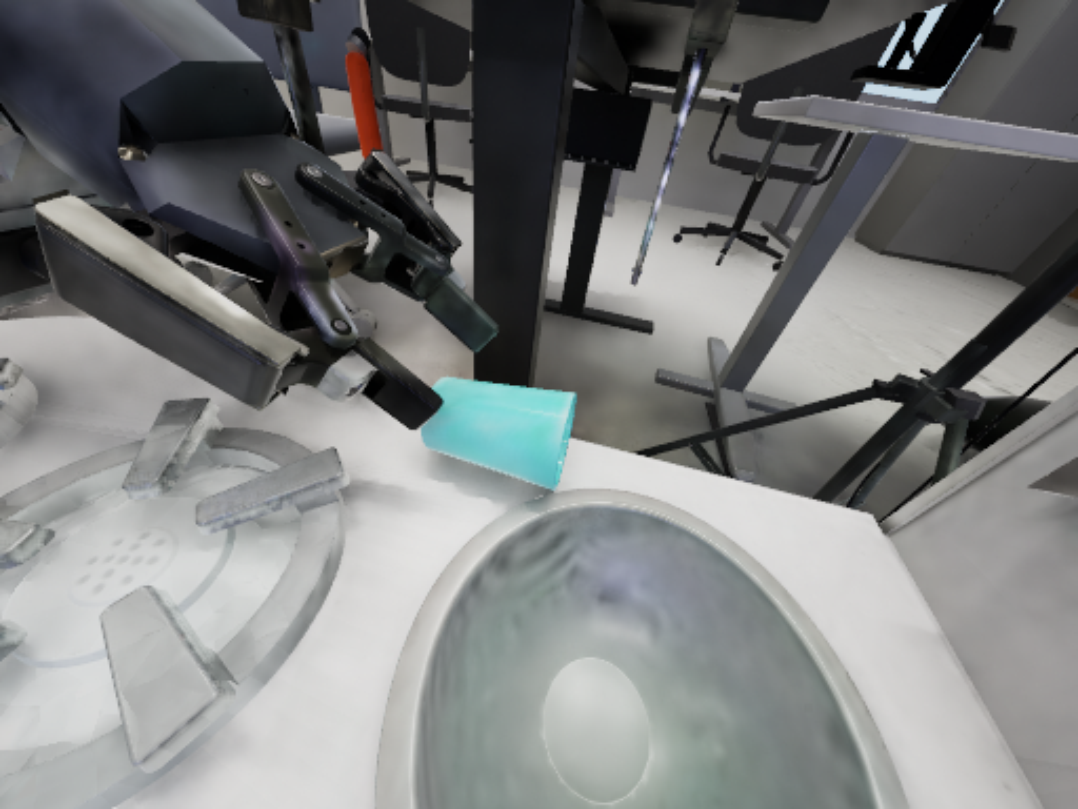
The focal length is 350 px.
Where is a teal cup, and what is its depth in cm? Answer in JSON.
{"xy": [540, 435], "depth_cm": 15.1}
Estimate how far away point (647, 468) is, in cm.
19.7
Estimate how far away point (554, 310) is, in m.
1.279
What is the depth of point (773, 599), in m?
0.147
